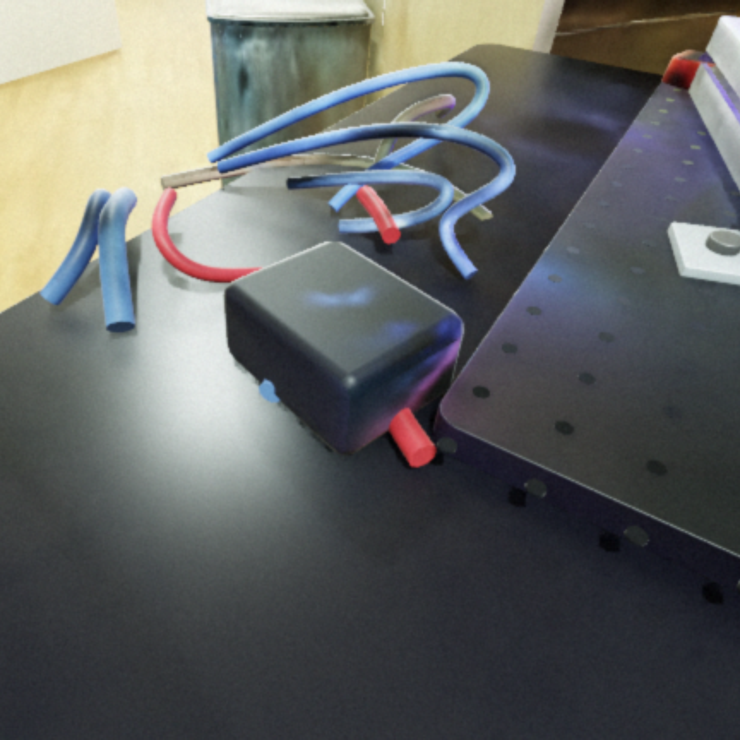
Quick one: is the power brick under 2 inches wide? Return a boolean. -> false
